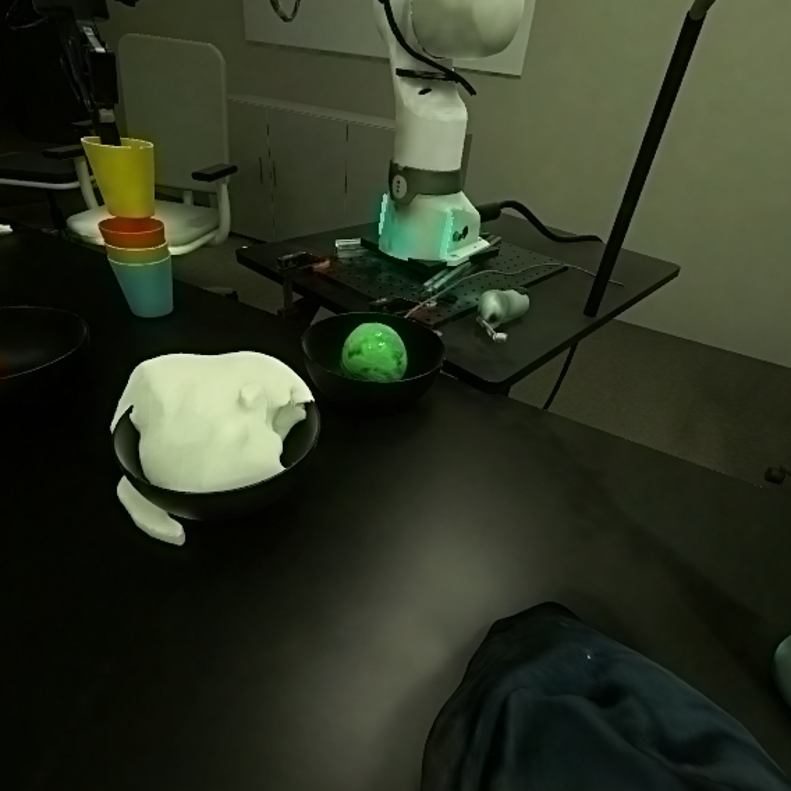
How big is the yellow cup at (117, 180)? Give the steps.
Real span ≈ 8.4 cm
Opposite edges: (117, 146), (117, 217)
Span in the image = 217 - 146 = 71 px
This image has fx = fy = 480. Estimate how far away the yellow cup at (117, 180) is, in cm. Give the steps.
Depth = focal length * real span / span in the image = 480 * 8.4 / 71 = 56.8 cm
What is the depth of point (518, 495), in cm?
47.9
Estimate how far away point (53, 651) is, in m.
0.32
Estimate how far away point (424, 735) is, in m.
0.30
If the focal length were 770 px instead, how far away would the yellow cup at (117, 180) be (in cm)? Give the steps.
Depth = focal length * real span / span in the image = 770 * 8.4 / 71 = 91.1 cm
